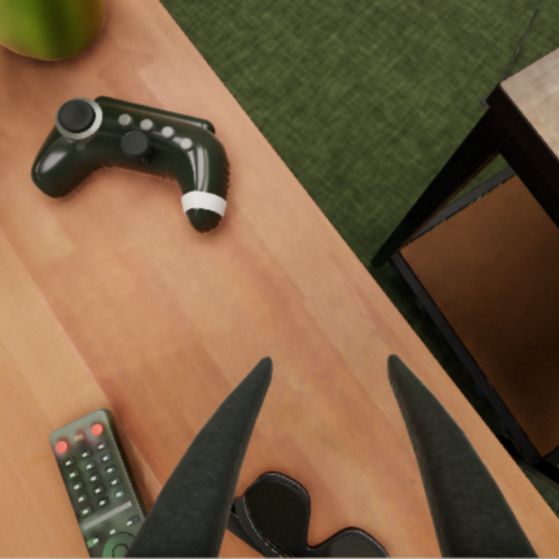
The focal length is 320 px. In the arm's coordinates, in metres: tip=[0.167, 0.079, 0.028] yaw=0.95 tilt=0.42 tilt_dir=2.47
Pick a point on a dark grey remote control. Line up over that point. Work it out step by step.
Dark grey remote control: at (120, 516)
Going straight down, the gripper lands at: (325, 350)
Error right in the picture ~ -0.148 m
Error up in the picture ~ -0.116 m
Picture right, in the arm's axes = (cos(yaw), sin(yaw)) = (cos(0.95), sin(0.95)) = (0.582, 0.813)
Picture up, in the arm's axes = (-sin(yaw), cos(yaw)) = (-0.813, 0.582)
Move = error right * picture right + error up * picture up = -0.148 * (0.582, 0.813) + (-0.116) * (-0.813, 0.582) = (0.008, -0.188) m
Goal = tip + move = (0.167, 0.079) + (0.008, -0.188) = (0.175, -0.109) m
Length of the move = sqrt(0.008**2 + (-0.188)**2) = 0.188 m
Lined up to begin with (within 0.02 m)? 0.188 >= 0.02, so no
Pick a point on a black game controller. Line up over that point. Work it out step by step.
Black game controller: at (71, 155)
Going straight down, the gripper lands at: (325, 350)
Error right in the picture ~ -0.208 m
Error up in the picture ~ 0.157 m
Picture right, in the arm's axes = (cos(yaw), sin(yaw)) = (cos(0.95), sin(0.95)) = (0.582, 0.813)
Picture up, in the arm's axes = (-sin(yaw), cos(yaw)) = (-0.813, 0.582)
Move = error right * picture right + error up * picture up = -0.208 * (0.582, 0.813) + 0.157 * (-0.813, 0.582) = (-0.249, -0.078) m
Goal = tip + move = (0.167, 0.079) + (-0.249, -0.078) = (-0.082, 0.001) m
Length of the move = sqrt((-0.249)**2 + (-0.078)**2) = 0.261 m
Lined up to begin with (within 0.02 m)? 0.261 >= 0.02, so no
